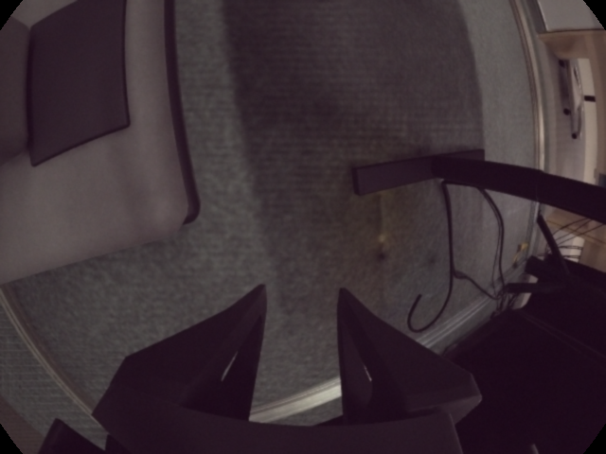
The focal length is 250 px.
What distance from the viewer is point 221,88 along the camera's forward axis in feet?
1.26

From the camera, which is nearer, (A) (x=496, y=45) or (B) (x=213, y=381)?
(B) (x=213, y=381)

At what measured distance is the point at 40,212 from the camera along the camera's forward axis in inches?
7.08

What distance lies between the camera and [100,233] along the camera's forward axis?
8.62 inches

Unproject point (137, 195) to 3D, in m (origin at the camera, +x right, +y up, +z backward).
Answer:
(-0.177, 0.034, -0.225)

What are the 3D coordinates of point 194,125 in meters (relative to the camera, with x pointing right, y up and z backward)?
(-0.194, 0.182, -0.391)

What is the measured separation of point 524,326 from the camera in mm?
857

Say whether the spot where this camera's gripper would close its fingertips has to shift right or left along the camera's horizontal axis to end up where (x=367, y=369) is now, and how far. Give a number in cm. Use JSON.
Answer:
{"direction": "right", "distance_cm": 1.8}

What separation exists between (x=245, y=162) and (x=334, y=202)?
0.671 ft

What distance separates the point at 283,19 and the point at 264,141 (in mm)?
265

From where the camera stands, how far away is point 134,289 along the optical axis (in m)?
0.43

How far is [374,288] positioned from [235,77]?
0.60 metres

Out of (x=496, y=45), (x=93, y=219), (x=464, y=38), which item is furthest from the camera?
(x=496, y=45)

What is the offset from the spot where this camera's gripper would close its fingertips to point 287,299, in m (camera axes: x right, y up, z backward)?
(-0.036, -0.134, -0.443)

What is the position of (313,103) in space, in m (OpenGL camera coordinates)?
(0.021, 0.243, -0.449)

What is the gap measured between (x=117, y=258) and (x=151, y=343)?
0.23 meters

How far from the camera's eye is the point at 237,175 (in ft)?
1.46

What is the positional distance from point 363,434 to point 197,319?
0.56m

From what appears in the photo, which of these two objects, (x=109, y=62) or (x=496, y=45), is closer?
(x=109, y=62)

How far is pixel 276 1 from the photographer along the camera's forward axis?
0.35 meters

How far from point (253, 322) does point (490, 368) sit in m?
1.18

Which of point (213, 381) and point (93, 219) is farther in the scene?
point (93, 219)

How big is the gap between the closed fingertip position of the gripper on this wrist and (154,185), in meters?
0.21

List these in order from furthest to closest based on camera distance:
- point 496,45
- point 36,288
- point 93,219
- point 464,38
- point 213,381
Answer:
1. point 496,45
2. point 464,38
3. point 36,288
4. point 93,219
5. point 213,381

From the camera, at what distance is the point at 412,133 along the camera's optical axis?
54.2cm

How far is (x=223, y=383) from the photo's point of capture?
81mm

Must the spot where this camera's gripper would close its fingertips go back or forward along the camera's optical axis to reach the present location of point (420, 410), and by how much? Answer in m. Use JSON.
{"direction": "back", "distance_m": 0.081}
